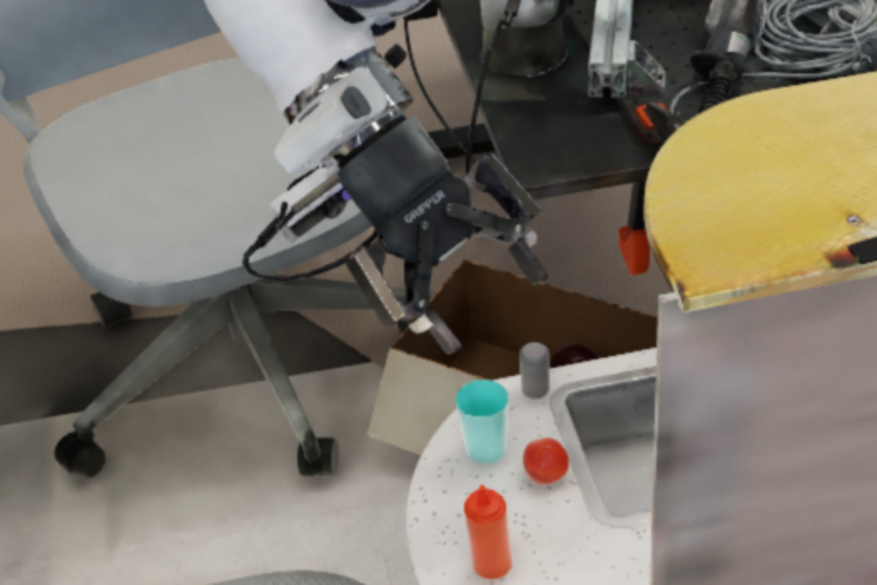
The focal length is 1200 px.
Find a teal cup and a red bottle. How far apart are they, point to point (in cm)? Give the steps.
Teal cup: pixel (486, 437), depth ≈ 107.8 cm
Red bottle: pixel (491, 567), depth ≈ 100.5 cm
Difference across the image ≈ 10.9 cm
Depth difference = 107.8 - 100.5 = 7.3 cm
Distance = sqrt(difference across the image^2 + depth difference^2) = sqrt(10.9^2 + 7.3^2) = 13.1 cm
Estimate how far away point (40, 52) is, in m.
1.690
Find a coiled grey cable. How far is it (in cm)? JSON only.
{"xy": [867, 4], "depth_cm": 124.5}
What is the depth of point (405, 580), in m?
1.717
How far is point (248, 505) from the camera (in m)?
1.828
